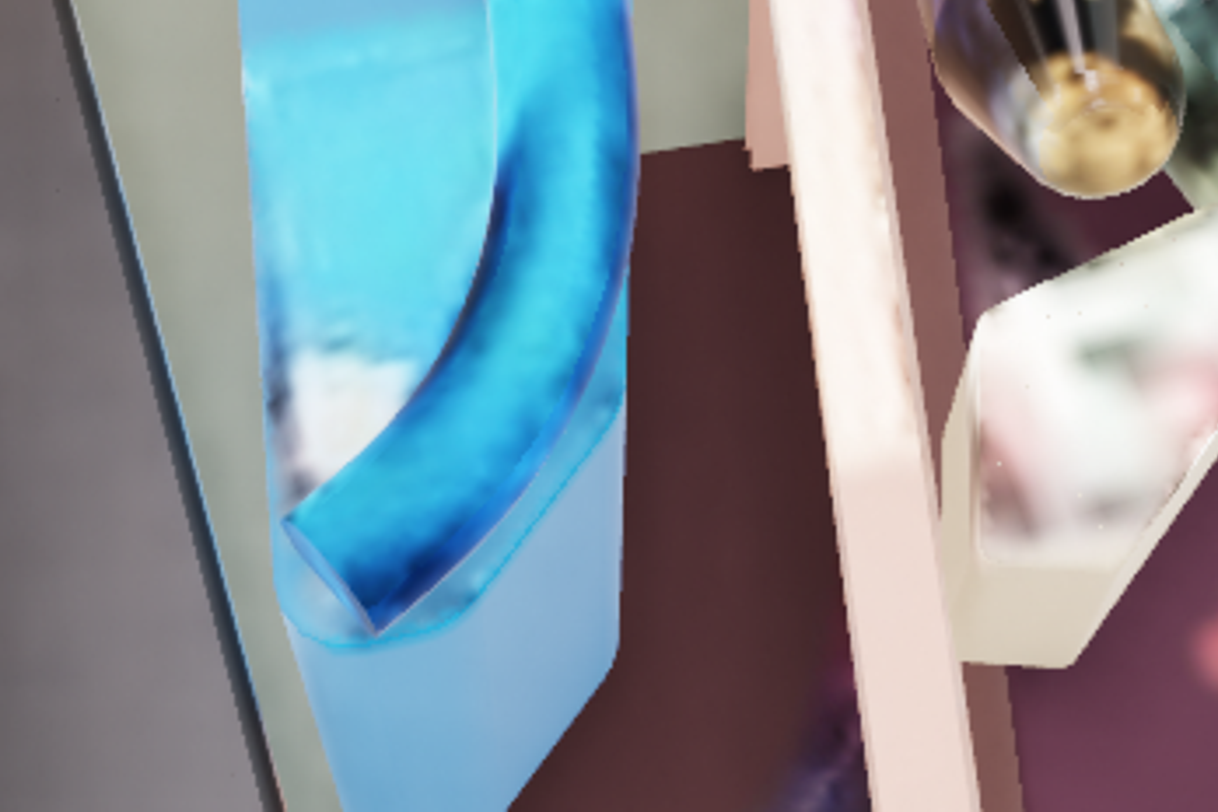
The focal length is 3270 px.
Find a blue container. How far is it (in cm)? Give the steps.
Position in the image: (449, 526)
Edges: (256, 303), (626, 292)
Span in pixels = sqrt((626 - 256)^2 + (303 - 292)^2) = 370 px
Actual span: about 7.7 cm
Distance = focal length * actual span / span in pixels = 3270 * 7.7 / 370 = 68.1 cm
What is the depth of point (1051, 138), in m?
0.60
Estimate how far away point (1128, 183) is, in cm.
60.4
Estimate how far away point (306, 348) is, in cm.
66.6
